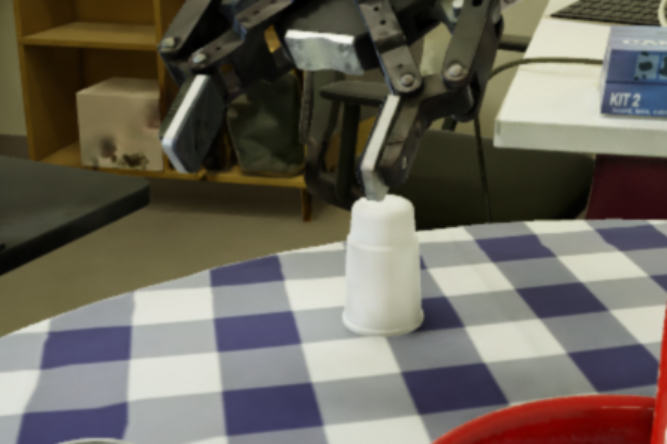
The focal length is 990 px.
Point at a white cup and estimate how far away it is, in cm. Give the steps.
Position in the image: (374, 281)
Endpoints: (345, 265), (420, 265)
Apparent size = 420 - 345 = 75 px
Physical size ~ 4.0 cm
Depth = focal length * physical size / apparent size = 990 * 4.0 / 75 = 52.8 cm
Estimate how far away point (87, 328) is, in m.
0.53
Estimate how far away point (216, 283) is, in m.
0.59
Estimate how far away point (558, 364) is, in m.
0.51
